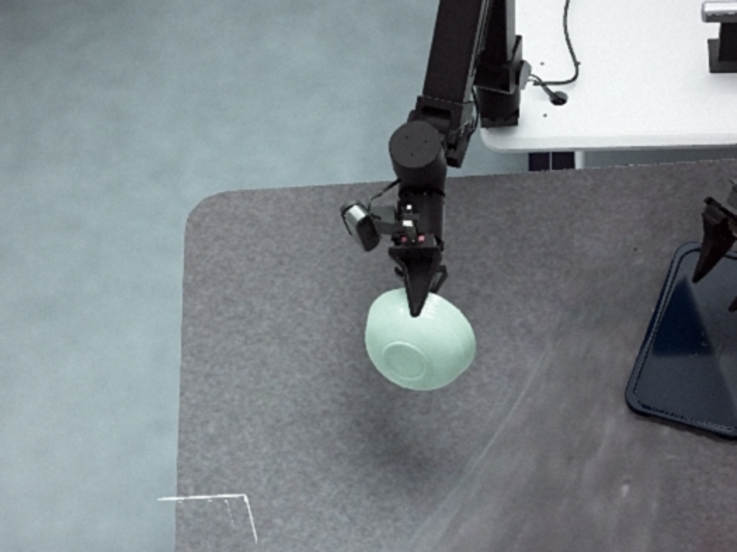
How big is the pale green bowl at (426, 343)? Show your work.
True size ≈ 13.2 cm
Opposite edges: (377, 299), (456, 377)
Apparent size = sqrt((456 - 377)^2 + (377 - 299)^2) = 111 px
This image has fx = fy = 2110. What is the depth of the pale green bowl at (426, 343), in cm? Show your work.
Depth = focal length * true size / apparent size = 2110 * 13.2 / 111 = 250.9 cm
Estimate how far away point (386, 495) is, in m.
2.589
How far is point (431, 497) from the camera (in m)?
2.580
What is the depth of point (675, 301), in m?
2.695
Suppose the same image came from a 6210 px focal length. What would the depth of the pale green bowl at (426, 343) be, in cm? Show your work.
Depth = focal length * true size / apparent size = 6210 * 13.2 / 111 = 738.5 cm
